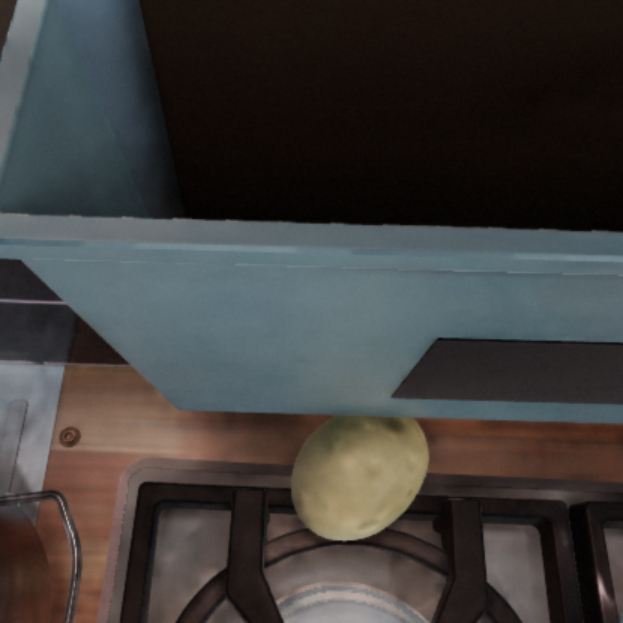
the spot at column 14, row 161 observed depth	3.3 inches
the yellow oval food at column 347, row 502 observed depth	6.9 inches
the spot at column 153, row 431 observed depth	9.1 inches
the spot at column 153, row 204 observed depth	5.7 inches
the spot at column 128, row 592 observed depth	7.4 inches
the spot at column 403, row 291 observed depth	3.8 inches
